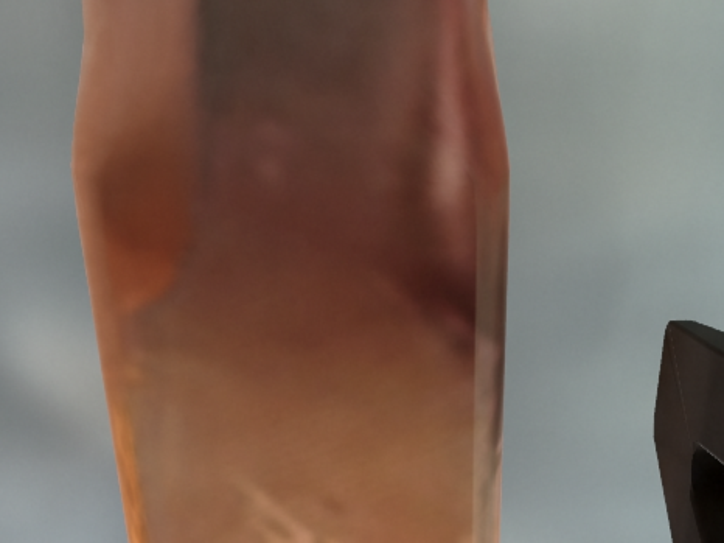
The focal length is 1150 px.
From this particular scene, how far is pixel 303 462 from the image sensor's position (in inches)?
4.31

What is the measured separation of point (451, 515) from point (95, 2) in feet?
0.195

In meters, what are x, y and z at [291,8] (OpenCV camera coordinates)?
(-0.005, -0.018, 0.080)

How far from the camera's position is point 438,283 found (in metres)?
0.097

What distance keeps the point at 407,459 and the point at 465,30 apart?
4.3 centimetres

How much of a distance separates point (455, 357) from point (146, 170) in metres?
0.031

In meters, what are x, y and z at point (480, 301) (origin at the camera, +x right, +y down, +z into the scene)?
(0.010, 0.002, 0.098)

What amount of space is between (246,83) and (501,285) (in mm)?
28

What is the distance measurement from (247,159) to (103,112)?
1.1 cm

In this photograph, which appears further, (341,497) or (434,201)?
(341,497)

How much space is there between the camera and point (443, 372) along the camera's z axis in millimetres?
102

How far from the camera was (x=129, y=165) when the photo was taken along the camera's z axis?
0.296 ft

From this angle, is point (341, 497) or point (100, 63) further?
point (341, 497)

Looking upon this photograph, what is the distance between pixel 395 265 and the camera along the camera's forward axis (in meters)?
0.095

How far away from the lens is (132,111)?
0.285ft

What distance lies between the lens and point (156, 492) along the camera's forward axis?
11.2cm

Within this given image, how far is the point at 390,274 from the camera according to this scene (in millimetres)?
96

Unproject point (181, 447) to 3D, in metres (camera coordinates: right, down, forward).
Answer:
(-0.017, 0.016, 0.109)

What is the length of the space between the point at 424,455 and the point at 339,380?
12 millimetres

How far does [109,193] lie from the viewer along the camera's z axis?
9.2 cm
